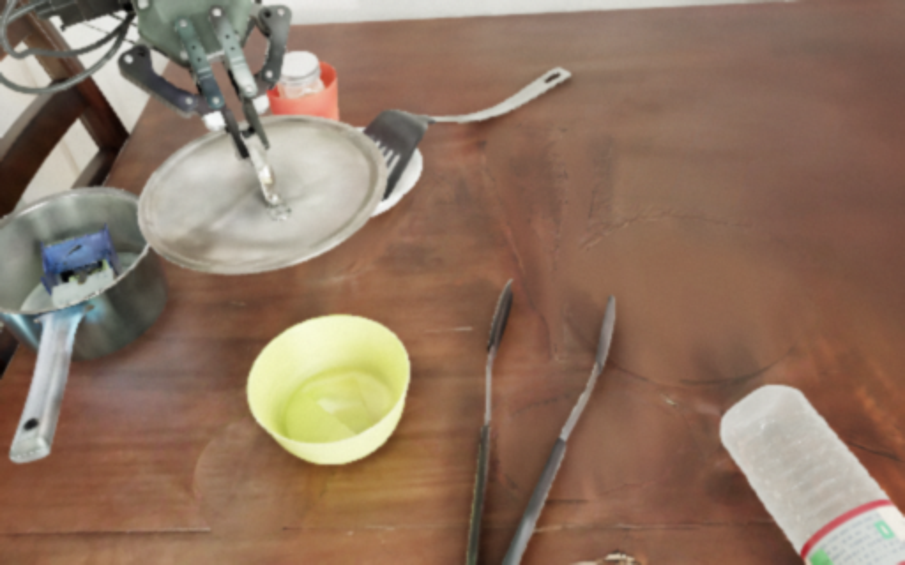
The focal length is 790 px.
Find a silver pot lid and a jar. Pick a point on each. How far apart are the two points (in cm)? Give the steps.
Silver pot lid: at (340, 170), depth ≈ 62.4 cm
Jar: at (288, 90), depth ≈ 79.1 cm
Difference across the image ≈ 12.7 cm
Depth difference = 79.1 - 62.4 = 16.7 cm
Total distance = sqrt(difference across the image^2 + depth difference^2) = sqrt(12.7^2 + 16.7^2) = 21.0 cm
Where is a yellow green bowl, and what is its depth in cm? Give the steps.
Location: (342, 371)
Edges: (247, 390), (406, 390)
Size in pixels = 406 - 247 = 159 px
True size ≈ 11.7 cm
Distance from the camera = focal length * true size / size in pixels = 790 * 11.7 / 159 = 58.1 cm
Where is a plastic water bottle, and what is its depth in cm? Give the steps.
Location: (798, 463)
Edges: (774, 520), (855, 455)
Size in pixels = sqrt((855 - 774)^2 + (520 - 455)^2) = 104 px
True size ≈ 6.4 cm
Distance from the camera = focal length * true size / size in pixels = 790 * 6.4 / 104 = 48.6 cm
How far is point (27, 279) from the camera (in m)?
0.713
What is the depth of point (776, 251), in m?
0.711
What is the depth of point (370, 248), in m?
0.750
